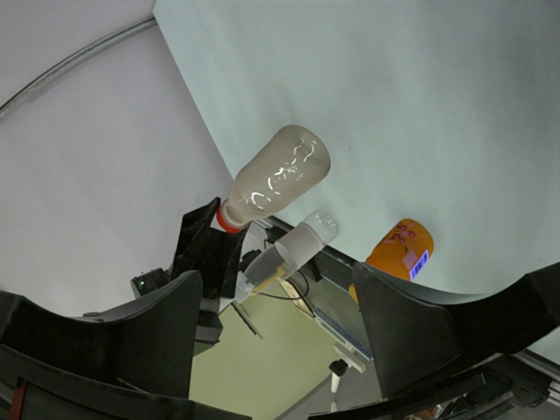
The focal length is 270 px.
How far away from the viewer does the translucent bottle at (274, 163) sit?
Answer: 21.2 cm
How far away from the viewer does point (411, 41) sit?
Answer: 17.8 cm
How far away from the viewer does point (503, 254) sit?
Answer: 21.1 cm
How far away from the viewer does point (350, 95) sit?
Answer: 28.0 cm
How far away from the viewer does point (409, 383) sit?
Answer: 7.2 cm
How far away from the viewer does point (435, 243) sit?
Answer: 30.0 cm
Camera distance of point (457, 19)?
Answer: 13.2 cm
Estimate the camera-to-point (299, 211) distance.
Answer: 59.6 cm
